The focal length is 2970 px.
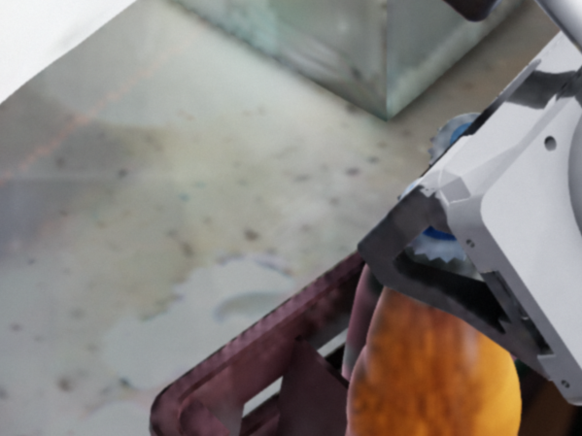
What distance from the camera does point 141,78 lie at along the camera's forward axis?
1306 millimetres

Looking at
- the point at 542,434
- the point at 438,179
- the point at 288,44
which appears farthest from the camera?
the point at 288,44

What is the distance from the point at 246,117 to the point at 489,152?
1.786 feet

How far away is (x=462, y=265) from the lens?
2.674ft

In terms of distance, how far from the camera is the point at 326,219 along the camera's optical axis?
1247 millimetres

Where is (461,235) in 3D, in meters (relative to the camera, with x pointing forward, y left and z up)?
(0.730, -0.042, -0.004)

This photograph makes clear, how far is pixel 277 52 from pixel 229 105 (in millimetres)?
33

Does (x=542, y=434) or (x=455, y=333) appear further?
(x=542, y=434)

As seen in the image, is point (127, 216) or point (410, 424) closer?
point (410, 424)

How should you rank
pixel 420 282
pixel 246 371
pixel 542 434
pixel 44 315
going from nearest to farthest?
pixel 420 282 → pixel 542 434 → pixel 246 371 → pixel 44 315

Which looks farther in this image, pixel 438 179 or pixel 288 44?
pixel 288 44

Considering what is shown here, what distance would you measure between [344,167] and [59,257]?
12.9 cm

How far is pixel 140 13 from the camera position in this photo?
1.334 meters

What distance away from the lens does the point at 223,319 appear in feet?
3.975

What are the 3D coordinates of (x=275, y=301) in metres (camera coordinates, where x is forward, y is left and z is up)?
(1.218, 0.006, -0.034)

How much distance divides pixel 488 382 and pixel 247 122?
45.1 centimetres

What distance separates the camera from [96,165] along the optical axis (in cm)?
127.1

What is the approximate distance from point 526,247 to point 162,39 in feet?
2.006

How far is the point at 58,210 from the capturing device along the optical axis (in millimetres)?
1254

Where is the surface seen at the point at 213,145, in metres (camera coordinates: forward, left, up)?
(1.278, 0.033, 0.031)

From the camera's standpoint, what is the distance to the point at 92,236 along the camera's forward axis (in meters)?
1.244

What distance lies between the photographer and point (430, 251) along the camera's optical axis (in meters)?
0.809

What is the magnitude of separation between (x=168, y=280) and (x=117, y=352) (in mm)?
43
